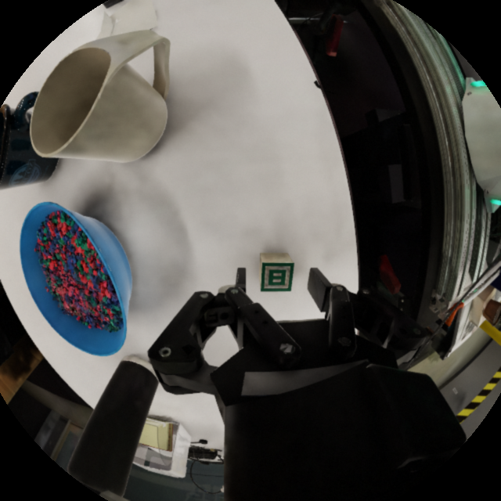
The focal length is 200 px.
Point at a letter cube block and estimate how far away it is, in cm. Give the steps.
Pixel: (281, 272)
Opposite edges: (259, 272), (293, 272)
Size in the image = 293 − 259 = 34 px
True size ≈ 3.0 cm
Distance from the camera = focal length × true size / size in the image = 200 × 3.0 / 34 = 17.6 cm
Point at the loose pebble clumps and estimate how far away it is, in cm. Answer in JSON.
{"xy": [49, 245], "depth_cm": 14.2}
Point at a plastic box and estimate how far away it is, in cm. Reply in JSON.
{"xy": [174, 437], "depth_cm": 27.6}
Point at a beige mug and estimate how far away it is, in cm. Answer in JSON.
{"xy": [73, 123], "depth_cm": 9.6}
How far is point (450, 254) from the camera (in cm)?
16.9
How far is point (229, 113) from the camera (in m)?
0.152
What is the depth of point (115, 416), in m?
0.140
